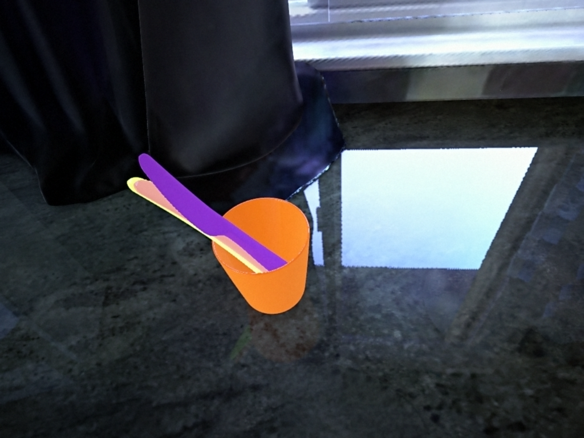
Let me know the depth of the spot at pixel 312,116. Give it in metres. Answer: 0.482
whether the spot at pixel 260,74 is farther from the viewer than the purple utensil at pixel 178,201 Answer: Yes
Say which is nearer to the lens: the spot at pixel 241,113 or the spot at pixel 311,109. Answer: spot at pixel 241,113
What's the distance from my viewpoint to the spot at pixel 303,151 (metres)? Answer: 0.472
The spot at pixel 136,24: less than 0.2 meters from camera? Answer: No
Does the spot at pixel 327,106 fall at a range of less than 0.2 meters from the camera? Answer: No
